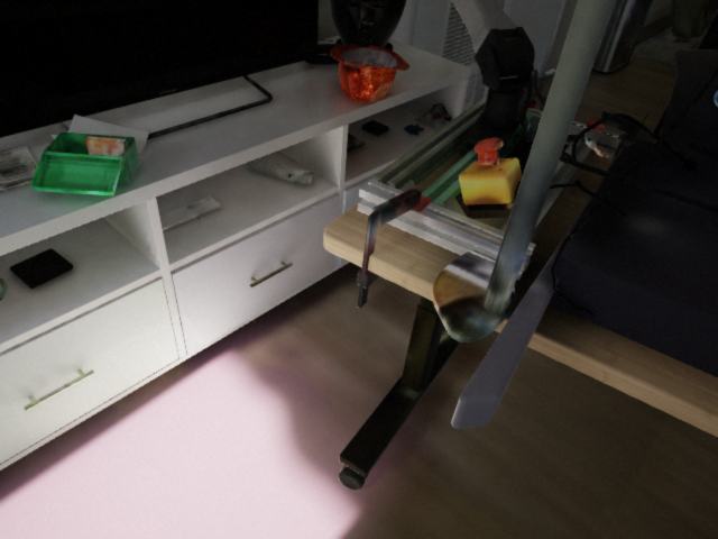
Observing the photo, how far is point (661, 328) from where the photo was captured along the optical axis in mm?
602

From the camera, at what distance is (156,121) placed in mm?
1217

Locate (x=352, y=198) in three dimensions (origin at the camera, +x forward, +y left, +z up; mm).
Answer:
(1518, 17, 201)

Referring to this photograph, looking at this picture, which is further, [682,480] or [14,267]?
[682,480]

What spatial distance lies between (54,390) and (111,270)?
26.6 cm

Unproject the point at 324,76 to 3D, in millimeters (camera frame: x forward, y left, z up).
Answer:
(1503, 96, 538)

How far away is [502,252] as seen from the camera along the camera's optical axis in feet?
1.91

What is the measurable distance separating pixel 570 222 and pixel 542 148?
0.36 meters

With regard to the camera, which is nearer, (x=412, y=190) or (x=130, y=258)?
(x=412, y=190)

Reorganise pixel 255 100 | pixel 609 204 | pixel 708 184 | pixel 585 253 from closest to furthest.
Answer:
pixel 585 253
pixel 609 204
pixel 708 184
pixel 255 100

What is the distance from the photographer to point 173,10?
1.16 metres

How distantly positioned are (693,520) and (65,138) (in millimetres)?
1576

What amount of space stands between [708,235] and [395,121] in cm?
123.8

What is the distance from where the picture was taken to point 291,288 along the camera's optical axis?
4.992 ft

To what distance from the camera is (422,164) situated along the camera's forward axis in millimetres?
837

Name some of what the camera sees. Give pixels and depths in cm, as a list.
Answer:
- white slab (183, 216): 128.2 cm
- orange hat (374, 70): 128.6 cm
- green plastic box (70, 168): 96.7 cm

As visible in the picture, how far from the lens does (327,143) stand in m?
1.42

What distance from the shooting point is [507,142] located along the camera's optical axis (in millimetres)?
902
